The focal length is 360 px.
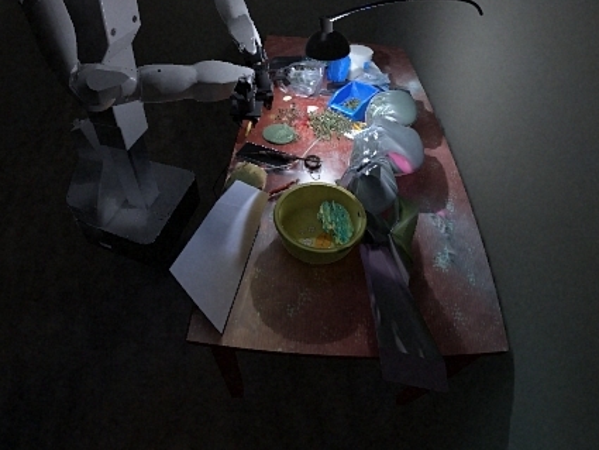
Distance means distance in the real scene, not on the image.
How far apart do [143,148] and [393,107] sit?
1033 millimetres

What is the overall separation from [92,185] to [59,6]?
3.080 feet

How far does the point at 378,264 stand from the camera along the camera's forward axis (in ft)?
2.702

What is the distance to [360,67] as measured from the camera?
55.07 inches

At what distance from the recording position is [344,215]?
96.4 cm

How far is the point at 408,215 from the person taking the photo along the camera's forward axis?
862 millimetres

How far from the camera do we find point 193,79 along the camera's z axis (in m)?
0.884

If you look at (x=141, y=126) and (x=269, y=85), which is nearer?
(x=269, y=85)

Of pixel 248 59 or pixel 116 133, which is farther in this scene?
pixel 116 133

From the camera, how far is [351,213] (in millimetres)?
966

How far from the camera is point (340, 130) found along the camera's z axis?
4.039ft

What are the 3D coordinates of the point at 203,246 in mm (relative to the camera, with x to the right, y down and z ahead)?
(-227, 52, 842)

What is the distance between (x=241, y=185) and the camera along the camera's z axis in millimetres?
993

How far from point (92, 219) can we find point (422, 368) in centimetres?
146.5

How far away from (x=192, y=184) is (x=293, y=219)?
94.4 cm

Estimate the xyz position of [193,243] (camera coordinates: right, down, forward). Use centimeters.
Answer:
(-25.2, 4.6, 84.5)

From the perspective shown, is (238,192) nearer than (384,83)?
Yes
